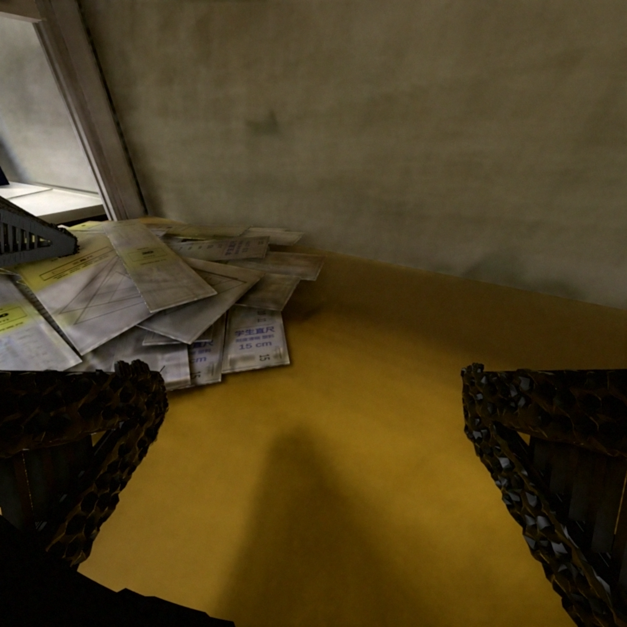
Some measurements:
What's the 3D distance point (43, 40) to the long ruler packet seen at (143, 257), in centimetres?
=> 34.2 centimetres
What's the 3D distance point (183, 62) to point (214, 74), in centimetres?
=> 4.7 centimetres
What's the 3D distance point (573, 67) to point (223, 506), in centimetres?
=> 30.3 centimetres
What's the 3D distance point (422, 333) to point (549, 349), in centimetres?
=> 7.2 centimetres
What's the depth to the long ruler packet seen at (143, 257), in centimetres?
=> 22.7 centimetres
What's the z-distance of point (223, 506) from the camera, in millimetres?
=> 105 millimetres
